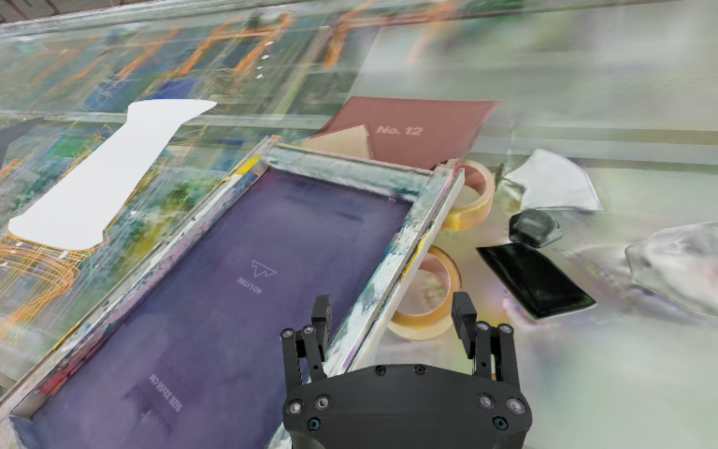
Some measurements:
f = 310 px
Tell me how far into the scene the reddish-brown sheet located at (416, 121) sits, measured from the camera. Use cm. Format: JSON
Answer: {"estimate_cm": 59.5}
how far between the white scrap located at (555, 188) and the reddish-brown sheet located at (416, 121)
Use cm. Format: JSON
Answer: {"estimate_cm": 27.0}
Would the white scrap located at (555, 188) be farther from the viewpoint than the white flat cutout located at (85, 191)? Format: JSON
Answer: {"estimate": false}
Camera-to-surface at (161, 127) range in cm? Format: JSON
Answer: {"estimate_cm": 78.6}
Estimate how far from the lens the surface at (425, 392) is. Use cm. Format: JSON
Answer: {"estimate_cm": 11.8}
From the camera, how far is the surface at (156, 136) in cm? Format: JSON
Answer: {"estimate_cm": 76.8}
